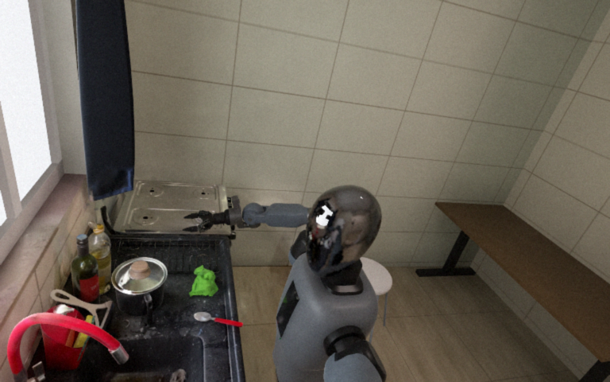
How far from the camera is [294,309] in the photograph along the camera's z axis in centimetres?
90.2

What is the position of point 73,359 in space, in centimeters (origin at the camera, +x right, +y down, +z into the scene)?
(-65.0, 47.1, 98.1)

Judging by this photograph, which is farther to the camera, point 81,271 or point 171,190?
point 171,190

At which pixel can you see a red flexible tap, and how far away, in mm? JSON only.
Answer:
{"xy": [104, 338], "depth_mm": 740}

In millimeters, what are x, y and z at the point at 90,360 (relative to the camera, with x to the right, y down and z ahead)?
(-663, 525, 1084)

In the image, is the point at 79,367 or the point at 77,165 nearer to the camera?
the point at 79,367

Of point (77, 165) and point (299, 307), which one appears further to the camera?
point (77, 165)

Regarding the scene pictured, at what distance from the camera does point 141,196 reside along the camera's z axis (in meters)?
1.833

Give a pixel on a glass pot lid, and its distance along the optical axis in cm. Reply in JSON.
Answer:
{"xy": [155, 272], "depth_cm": 121.6}

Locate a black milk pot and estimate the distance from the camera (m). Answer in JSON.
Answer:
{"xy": [136, 302], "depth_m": 1.163}

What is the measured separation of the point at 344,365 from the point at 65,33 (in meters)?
1.300

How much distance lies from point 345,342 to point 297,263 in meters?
0.246

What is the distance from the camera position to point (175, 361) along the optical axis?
1.174 m

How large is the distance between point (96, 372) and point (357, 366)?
87.7cm

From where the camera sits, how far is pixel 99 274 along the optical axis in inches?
47.13

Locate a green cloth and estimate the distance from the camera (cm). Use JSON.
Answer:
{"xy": [205, 281], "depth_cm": 133.8}

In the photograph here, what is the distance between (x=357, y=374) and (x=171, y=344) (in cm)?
75.1

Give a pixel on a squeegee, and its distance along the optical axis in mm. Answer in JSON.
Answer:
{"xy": [95, 306], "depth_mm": 1129}

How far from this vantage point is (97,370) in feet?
3.600

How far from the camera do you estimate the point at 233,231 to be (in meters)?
1.782

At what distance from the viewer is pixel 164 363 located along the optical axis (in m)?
1.163

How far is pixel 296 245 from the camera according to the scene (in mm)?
1101

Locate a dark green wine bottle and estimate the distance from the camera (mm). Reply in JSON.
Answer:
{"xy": [84, 267], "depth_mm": 1075}
